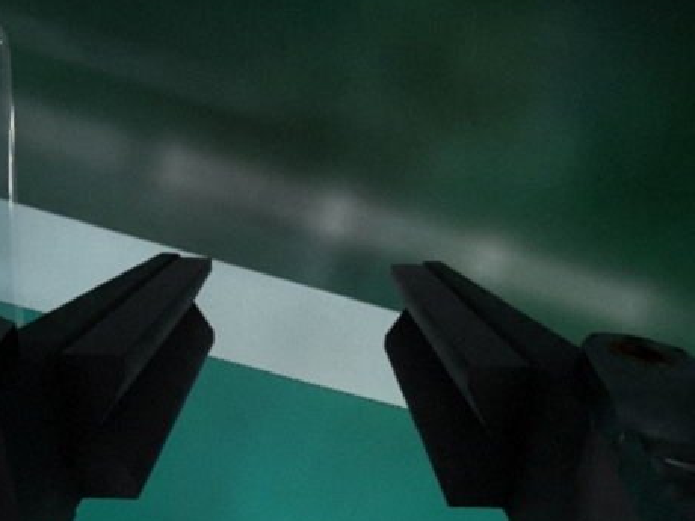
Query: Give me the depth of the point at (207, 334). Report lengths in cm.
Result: 10.2
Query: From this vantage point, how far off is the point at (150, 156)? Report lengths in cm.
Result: 16.2
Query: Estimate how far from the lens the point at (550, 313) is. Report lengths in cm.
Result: 19.1
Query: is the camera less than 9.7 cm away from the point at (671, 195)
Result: no
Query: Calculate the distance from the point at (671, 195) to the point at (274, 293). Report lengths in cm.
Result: 15.6
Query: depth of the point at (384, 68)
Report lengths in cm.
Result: 16.4
